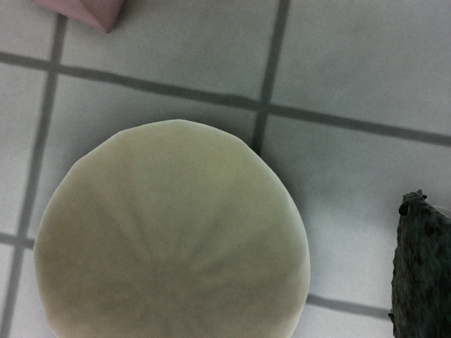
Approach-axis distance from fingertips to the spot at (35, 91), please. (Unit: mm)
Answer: approx. 33mm
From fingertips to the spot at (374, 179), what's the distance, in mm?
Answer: approx. 48mm
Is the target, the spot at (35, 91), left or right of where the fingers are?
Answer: left
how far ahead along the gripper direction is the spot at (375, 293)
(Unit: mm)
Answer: approx. 16mm
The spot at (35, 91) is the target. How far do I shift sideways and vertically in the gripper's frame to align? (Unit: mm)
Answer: left 33mm, up 21mm
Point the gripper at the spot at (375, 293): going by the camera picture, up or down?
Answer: down
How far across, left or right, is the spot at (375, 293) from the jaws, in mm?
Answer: right 42mm
